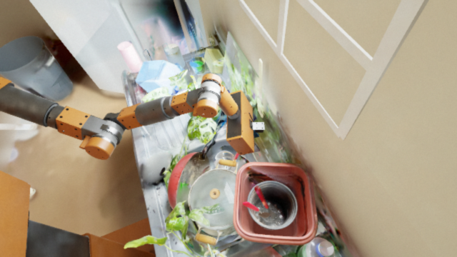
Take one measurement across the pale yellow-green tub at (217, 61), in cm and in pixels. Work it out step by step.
True size ≈ 14.3 cm
Edge pixels: (214, 45), (214, 73)
Apparent size = 73 - 45 = 28 px
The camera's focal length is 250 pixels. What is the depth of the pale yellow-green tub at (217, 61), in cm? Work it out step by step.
Depth = focal length × true size / apparent size = 250 × 14.3 / 28 = 127.7 cm
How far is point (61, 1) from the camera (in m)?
1.632
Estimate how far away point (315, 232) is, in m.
0.648
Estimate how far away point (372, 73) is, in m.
0.360
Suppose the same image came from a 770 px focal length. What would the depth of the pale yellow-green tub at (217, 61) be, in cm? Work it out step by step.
Depth = focal length × true size / apparent size = 770 × 14.3 / 28 = 393.2 cm
